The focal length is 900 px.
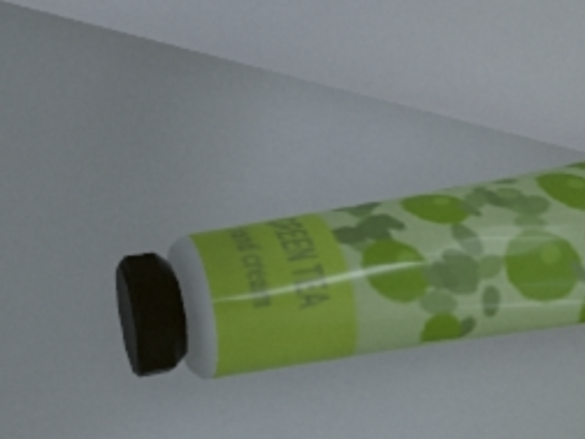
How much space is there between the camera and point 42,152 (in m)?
0.180

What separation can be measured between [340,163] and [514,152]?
0.121ft

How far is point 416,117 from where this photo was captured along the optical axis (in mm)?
199

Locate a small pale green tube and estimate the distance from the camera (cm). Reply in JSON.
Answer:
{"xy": [372, 282], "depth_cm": 14.9}

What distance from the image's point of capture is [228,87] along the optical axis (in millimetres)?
197

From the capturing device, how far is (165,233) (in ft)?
0.568

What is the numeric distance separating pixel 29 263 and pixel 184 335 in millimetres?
40

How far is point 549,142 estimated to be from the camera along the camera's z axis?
19.8 cm

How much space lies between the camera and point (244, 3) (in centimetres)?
19.1

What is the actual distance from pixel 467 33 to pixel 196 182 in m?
0.062

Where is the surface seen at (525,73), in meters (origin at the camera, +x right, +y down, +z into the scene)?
(0.046, -0.030, 0.189)

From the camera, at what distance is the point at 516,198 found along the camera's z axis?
16.8 cm

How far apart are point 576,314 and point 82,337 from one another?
8.4 cm

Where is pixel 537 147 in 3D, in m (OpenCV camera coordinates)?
(0.050, -0.016, 0.198)

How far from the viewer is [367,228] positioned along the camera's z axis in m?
0.154
